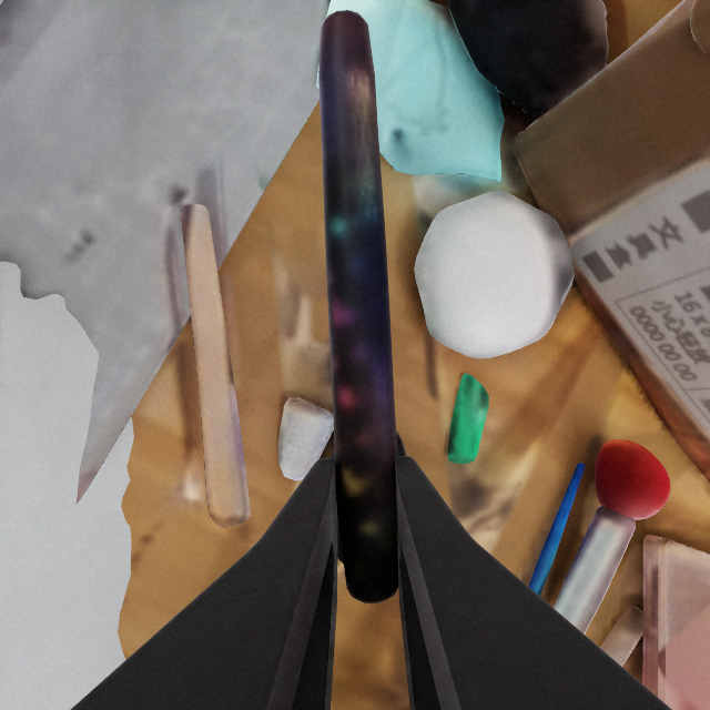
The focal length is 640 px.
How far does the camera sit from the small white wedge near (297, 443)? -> 198 millimetres.
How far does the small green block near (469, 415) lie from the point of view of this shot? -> 215 millimetres.
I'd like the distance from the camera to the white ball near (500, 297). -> 205 millimetres.
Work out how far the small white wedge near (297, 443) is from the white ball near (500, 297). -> 80 millimetres.
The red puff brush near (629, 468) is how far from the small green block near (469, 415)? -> 54 millimetres.
